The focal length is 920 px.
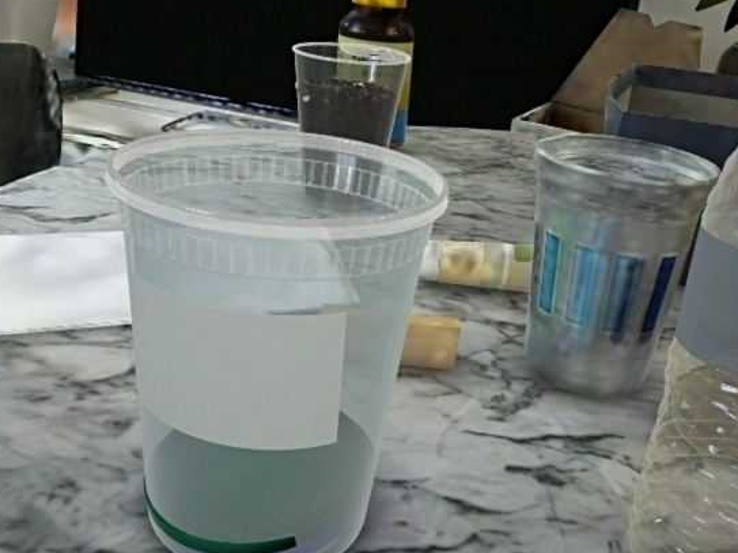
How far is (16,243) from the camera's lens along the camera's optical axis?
0.601 m

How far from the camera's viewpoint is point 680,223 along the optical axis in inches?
17.57

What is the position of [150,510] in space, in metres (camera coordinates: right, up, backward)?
(-0.080, -0.086, -0.341)

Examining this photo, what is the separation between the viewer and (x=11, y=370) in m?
0.452

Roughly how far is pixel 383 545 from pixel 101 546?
4.11 inches

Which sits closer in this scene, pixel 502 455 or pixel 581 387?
pixel 502 455

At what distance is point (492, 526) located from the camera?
14.61 inches

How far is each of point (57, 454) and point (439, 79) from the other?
1.123m

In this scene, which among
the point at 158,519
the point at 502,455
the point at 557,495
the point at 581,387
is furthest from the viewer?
the point at 581,387

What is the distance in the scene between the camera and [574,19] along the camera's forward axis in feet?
4.365

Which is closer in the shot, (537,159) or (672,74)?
(537,159)

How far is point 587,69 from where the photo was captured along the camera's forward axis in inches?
51.44

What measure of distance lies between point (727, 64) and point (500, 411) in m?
0.894

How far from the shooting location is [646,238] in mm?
443

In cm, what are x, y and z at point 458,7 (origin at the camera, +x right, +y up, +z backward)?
(13.5, 40.5, -138.5)

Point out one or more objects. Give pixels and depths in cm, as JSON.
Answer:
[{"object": "cup", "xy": [617, 242], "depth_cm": 44.5}, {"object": "white paper napkin", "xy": [6, 280], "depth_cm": 54.5}, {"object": "clear water bottle", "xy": [737, 455], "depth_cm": 31.2}]

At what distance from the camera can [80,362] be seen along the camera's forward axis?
467 mm

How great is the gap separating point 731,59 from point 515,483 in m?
0.952
